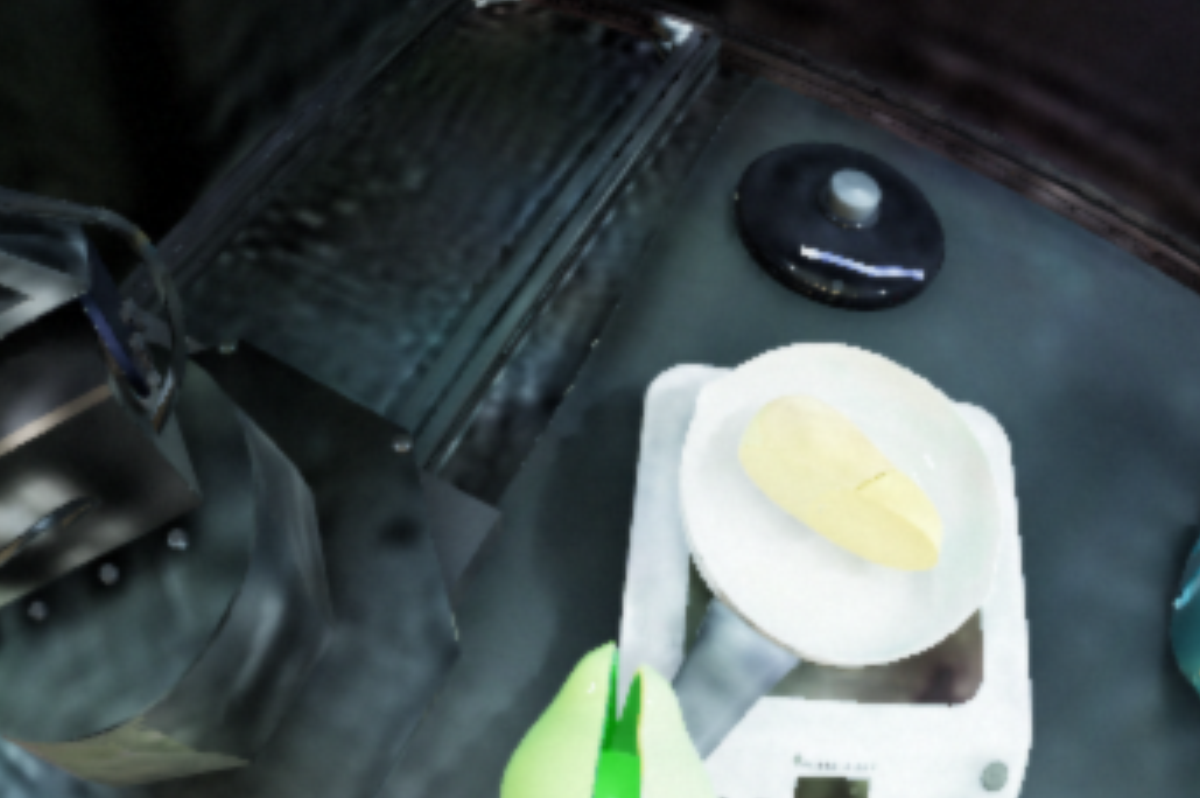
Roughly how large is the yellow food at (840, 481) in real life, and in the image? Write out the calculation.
True size: about 7.7 cm
Edge pixels: (754, 416), (937, 554)
Apparent size = sqrt((937 - 754)^2 + (554 - 416)^2) = 229 px
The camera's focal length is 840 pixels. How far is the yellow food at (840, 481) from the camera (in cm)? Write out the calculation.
Depth = focal length * true size / apparent size = 840 * 7.7 / 229 = 28.2 cm
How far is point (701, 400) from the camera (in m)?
0.286
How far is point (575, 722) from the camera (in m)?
0.113
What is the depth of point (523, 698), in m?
0.297
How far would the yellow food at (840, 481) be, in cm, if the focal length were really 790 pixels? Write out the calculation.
Depth = focal length * true size / apparent size = 790 * 7.7 / 229 = 26.6 cm
